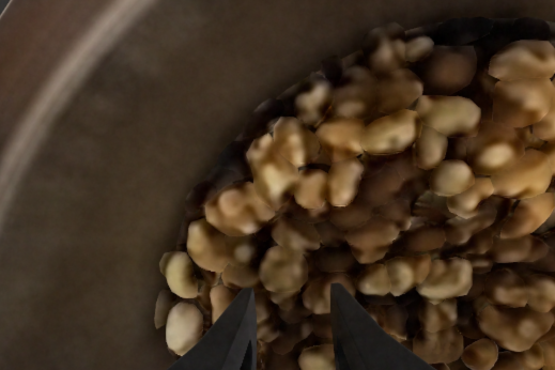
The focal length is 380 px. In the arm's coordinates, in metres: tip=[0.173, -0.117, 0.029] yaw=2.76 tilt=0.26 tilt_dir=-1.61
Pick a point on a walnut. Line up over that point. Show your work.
Walnut: pixel (279, 271)
Spot straight below the gripper: (295, 283)
Gap right in the picture ~ -0.004 m
Gap up in the picture ~ 0.006 m
Picture right, in the arm's axes = (cos(yaw), sin(yaw)) = (cos(2.76), sin(2.76)) = (-0.928, 0.372)
Picture up, in the arm's axes = (-sin(yaw), cos(yaw)) = (-0.372, -0.928)
Move = gap right * picture right + gap up * picture up = -0.004 * (-0.928, 0.372) + 0.006 * (-0.372, -0.928) = (0.001, -0.007) m
Goal = tip + move = (0.173, -0.117) + (0.001, -0.007) = (0.174, -0.124) m
Distance to move = sqrt(0.001**2 + (-0.007)**2) = 0.007 m
Already lined up (within 0.02 m)? 0.007 < 0.02, so yes
